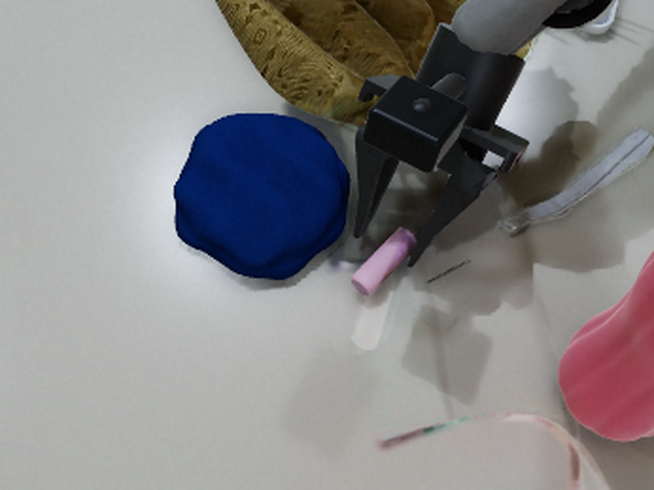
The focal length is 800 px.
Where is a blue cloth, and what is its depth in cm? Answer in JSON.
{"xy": [265, 190], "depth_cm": 52.6}
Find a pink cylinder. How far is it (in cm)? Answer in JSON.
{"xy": [397, 245], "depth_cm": 53.1}
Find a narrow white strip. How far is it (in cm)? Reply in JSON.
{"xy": [637, 142], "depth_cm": 58.4}
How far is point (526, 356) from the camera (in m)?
0.522
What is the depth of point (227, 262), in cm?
53.1
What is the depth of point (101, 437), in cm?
49.6
